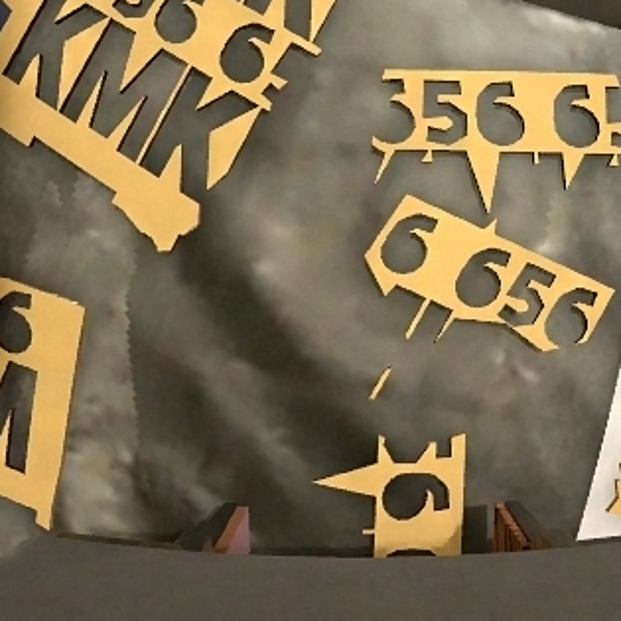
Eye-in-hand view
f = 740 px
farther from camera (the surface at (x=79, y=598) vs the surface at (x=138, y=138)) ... the surface at (x=138, y=138)
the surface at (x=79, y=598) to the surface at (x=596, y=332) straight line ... 17 cm
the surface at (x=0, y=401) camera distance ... 23 cm
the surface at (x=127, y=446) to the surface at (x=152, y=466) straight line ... 1 cm
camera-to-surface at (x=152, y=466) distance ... 23 cm
